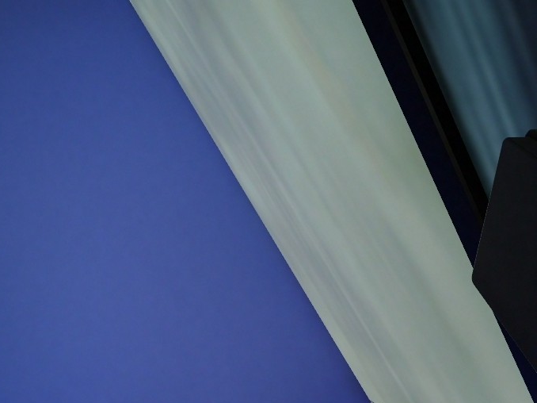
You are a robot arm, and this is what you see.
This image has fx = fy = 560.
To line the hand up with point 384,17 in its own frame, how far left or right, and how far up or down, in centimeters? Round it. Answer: Right 5 centimeters / up 1 centimeter.
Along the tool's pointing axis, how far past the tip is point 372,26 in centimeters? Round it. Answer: 13 centimeters.
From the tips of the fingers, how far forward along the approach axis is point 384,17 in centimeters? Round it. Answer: 12 centimeters.
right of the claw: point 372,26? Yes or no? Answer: Yes.
